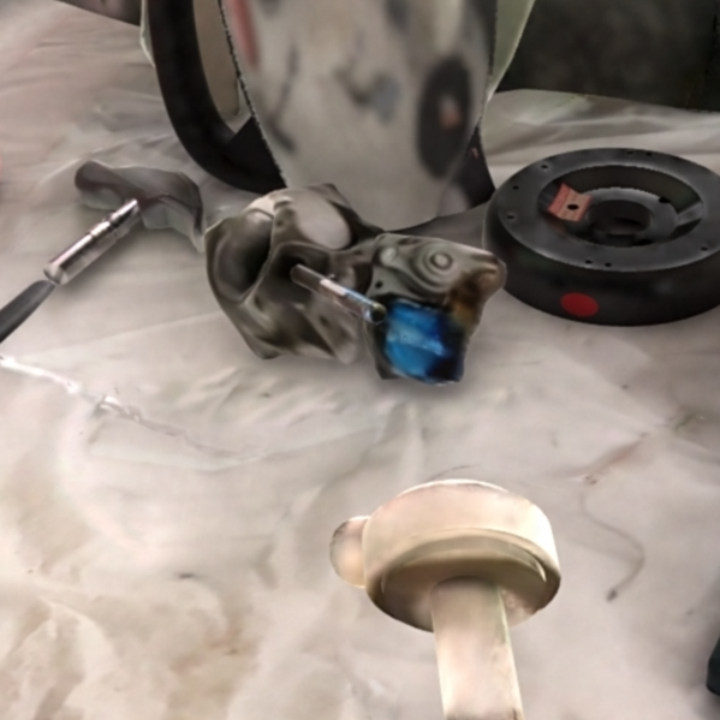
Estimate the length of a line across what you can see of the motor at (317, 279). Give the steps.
Real size ≈ 14.9 cm
Edge pixels: (205, 231), (468, 345)
Apparent size = sqrt((468 - 205)^2 + (345 - 231)^2) = 287 px
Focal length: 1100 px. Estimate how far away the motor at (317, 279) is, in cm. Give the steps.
Distance from the camera = focal length * real size / apparent size = 1100 * 14.9 / 287 = 57.1 cm
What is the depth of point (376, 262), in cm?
56.6
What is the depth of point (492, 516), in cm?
15.8
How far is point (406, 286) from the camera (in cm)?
56.0
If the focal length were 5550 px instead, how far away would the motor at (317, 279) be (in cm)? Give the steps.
Distance from the camera = focal length * real size / apparent size = 5550 * 14.9 / 287 = 288.1 cm
